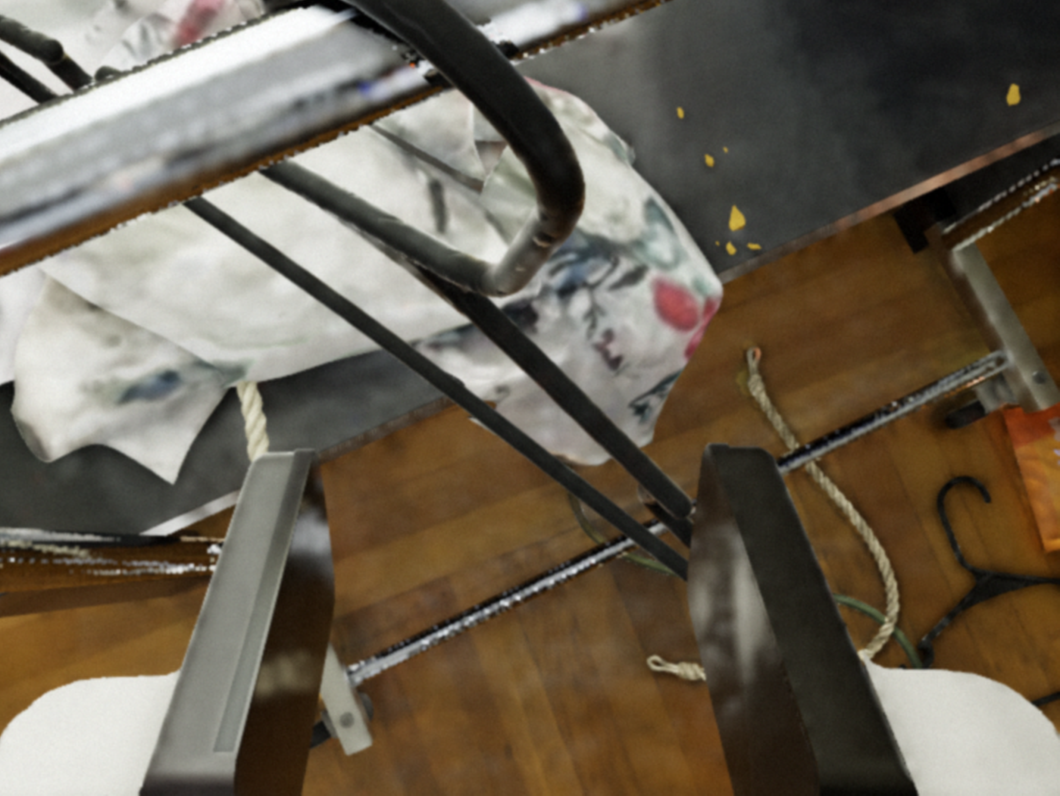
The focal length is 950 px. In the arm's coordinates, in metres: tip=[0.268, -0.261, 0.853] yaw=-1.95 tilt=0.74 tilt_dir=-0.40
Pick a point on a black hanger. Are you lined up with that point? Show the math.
Black hanger: at (446, 49)
Going straight down, the gripper lands at: (484, 536)
Gap right in the picture ≈ -0.008 m
Gap up in the picture ≈ 0.054 m
Picture right, in the arm's axes = (cos(yaw), sin(yaw)) = (cos(-1.95), sin(-1.95)) = (-0.370, -0.929)
Picture up, in the arm's axes = (-sin(yaw), cos(yaw)) = (0.929, -0.370)
Move = gap right * picture right + gap up * picture up = -0.008 * (-0.370, -0.929) + 0.054 * (0.929, -0.370) = (0.053, -0.013) m
New position = tip + move = (0.268, -0.261) + (0.053, -0.013) = (0.321, -0.274) m
Length of the move = sqrt(0.053^2 + (-0.013)^2) = 0.055 m
Lined up (within 0.02 m)? 0.055 >= 0.02, so no
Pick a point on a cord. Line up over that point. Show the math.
Cord: at (258, 445)
Going straight down, the gripper lands at: (484, 536)
Gap right in the picture ≈ -0.125 m
Gap up in the picture ≈ 0.048 m
Picture right, in the arm's axes = (cos(yaw), sin(yaw)) = (cos(-1.95), sin(-1.95)) = (-0.370, -0.929)
Picture up, in the arm's axes = (-sin(yaw), cos(yaw)) = (0.929, -0.370)
Move = gap right * picture right + gap up * picture up = -0.125 * (-0.370, -0.929) + 0.048 * (0.929, -0.370) = (0.091, 0.098) m
New position = tip + move = (0.268, -0.261) + (0.091, 0.098) = (0.359, -0.163) m
Length of the move = sqrt(0.091^2 + 0.098^2) = 0.134 m
Lined up before moving (within 0.02 m)? 0.134 >= 0.02, so no
